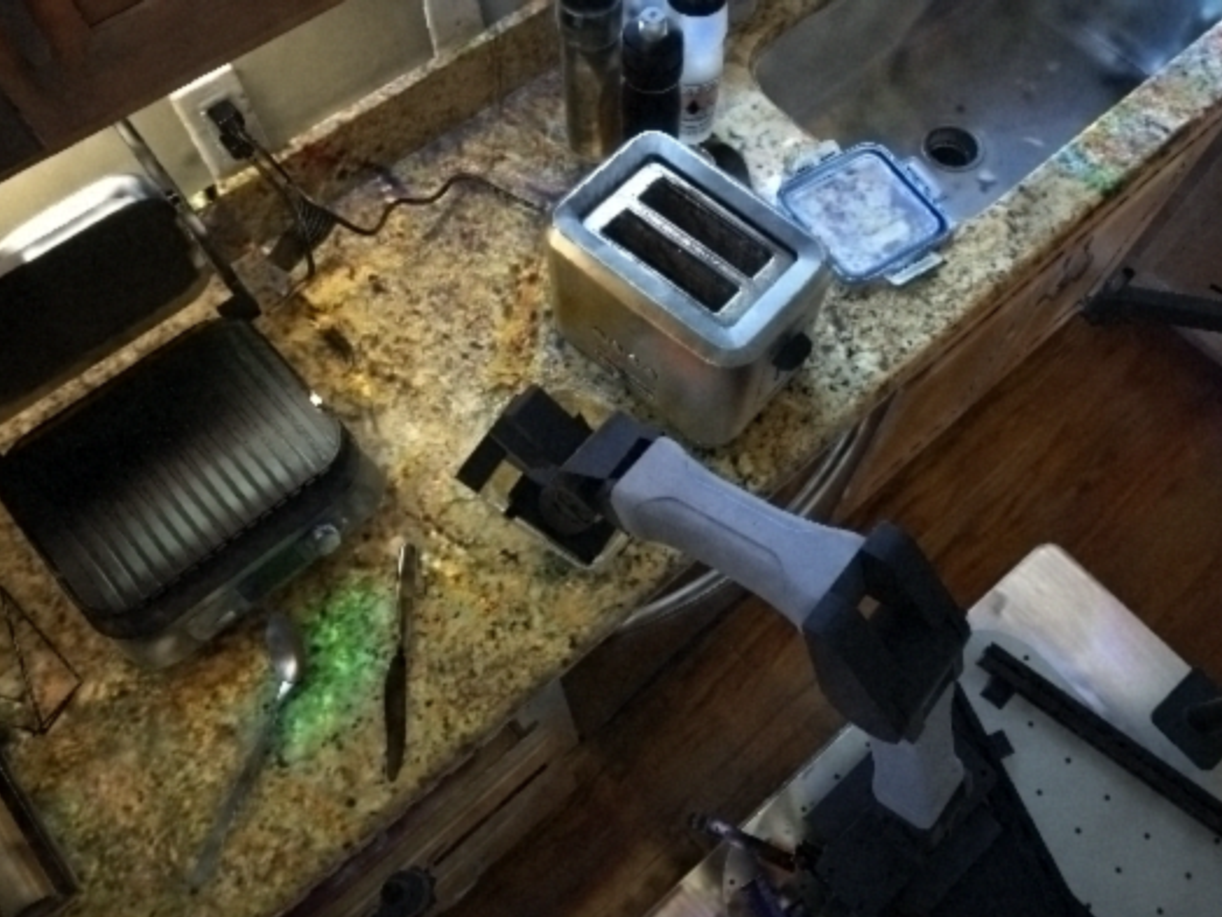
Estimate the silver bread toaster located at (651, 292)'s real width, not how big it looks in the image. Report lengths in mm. around 288 mm
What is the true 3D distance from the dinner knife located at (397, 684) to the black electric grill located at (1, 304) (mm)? around 477 mm
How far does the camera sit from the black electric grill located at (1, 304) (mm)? around 800 mm
